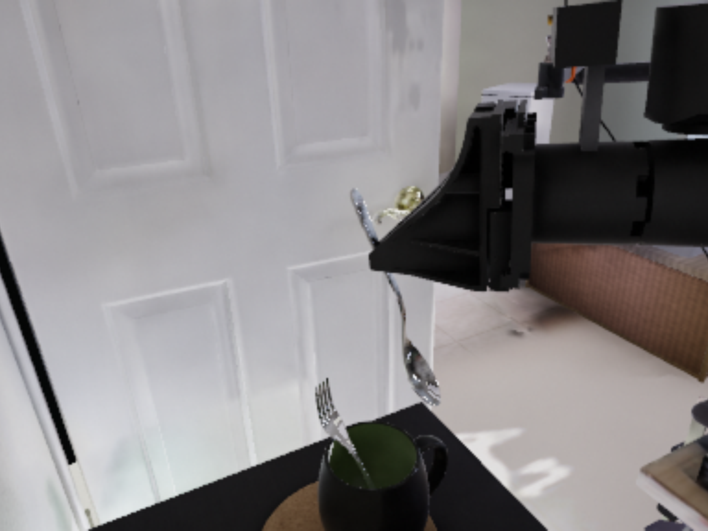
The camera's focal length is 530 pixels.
Q1. Distance of the silver spoon at x=413, y=373 from the lens, in meters?
A1. 0.400 meters

Q2. which of the surface at x=469, y=264 and the surface at x=688, y=50 does the camera see from farther away
A2. The surface at x=469, y=264

Q3. how far is the silver spoon at x=413, y=373 from the silver fork at x=330, y=428 in real life
In meters, please.
A3. 0.144 meters

Q4. Tell me how far into the scene the surface at x=472, y=172 sits, measured from the camera. In meters, please.
A4. 0.302 meters

Q5. Is the surface at x=548, y=168 set back farther from the camera than the silver fork at x=330, y=428? Yes or no?
A5. No

Q6. Quick one: the surface at x=439, y=489 or the surface at x=356, y=203, which is farther out from the camera?
A6. The surface at x=439, y=489

Q7. How far from the camera would you say the surface at x=659, y=107 is, in meters?
A7. 0.260 meters

